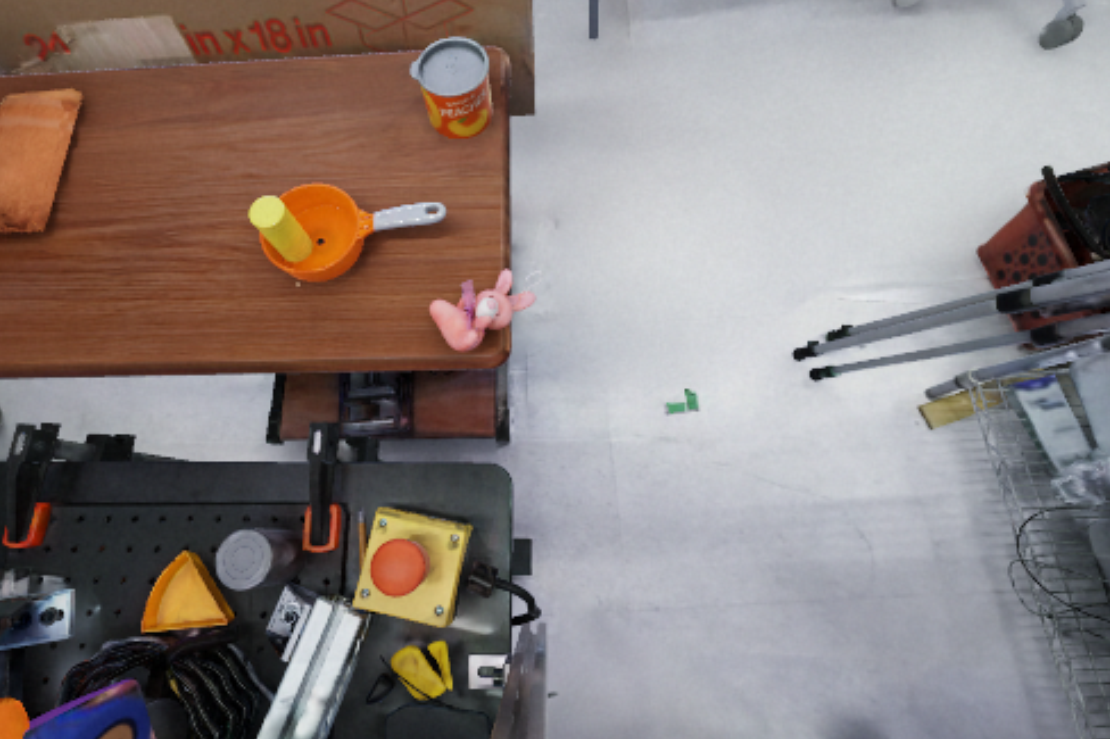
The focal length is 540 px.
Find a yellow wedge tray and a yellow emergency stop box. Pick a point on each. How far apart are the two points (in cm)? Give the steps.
Yellow wedge tray: pixel (171, 608), depth: about 44.5 cm
Yellow emergency stop box: pixel (401, 551), depth: about 36.4 cm
Gap in the image plane: about 21.7 cm
Depth gap = 44.5 - 36.4 = 8.1 cm
Distance = sqrt(gap in the image plane^2 + depth gap^2) = sqrt(21.7^2 + 8.1^2) = 23.2 cm
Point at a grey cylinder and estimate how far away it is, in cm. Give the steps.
Pixel: (278, 565)
Edge pixels: (216, 559), (306, 559)
Apparent span = 306 - 216 = 90 px
Real span: about 6.9 cm
Distance = focal length * real span / apparent span = 540 * 6.9 / 90 = 41.4 cm
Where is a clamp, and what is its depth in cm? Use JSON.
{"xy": [21, 521], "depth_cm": 46.7}
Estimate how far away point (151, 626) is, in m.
0.437
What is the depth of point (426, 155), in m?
0.525
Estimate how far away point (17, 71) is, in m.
0.618
